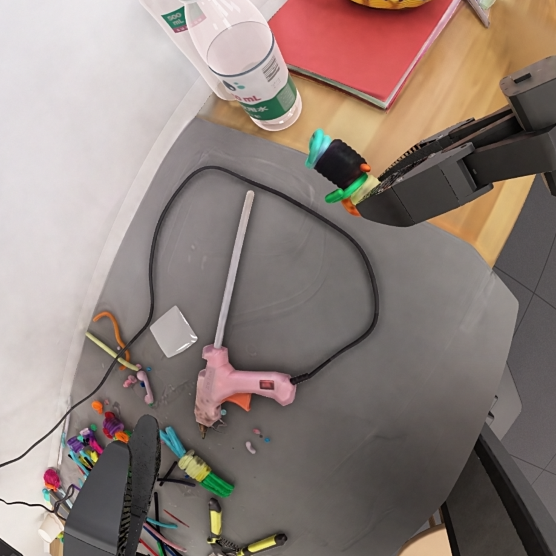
I need the actual distance from the spot at 547,290 to the black doll seen at 325,153, not the on-screen one.
a. 9.8 in b. 4.5 in c. 21.4 in d. 46.6 in
d.
Say the depth of the spot at 135,401.
a. 32.6 in b. 15.2 in c. 7.1 in
b.
Figure out whether the clear water bottle seen at 246,68 or the pink hot glue gun seen at 209,396 is nearer the camera.
a. the clear water bottle b. the pink hot glue gun
a.
Range to the white glue stick seen at 228,290?
a. 3.2 in b. 12.7 in c. 25.5 in d. 6.3 in
b.
From this vantage point, how far off is the spot at 471,519?
a. 19.5 in b. 7.4 in c. 12.0 in d. 31.6 in
c.
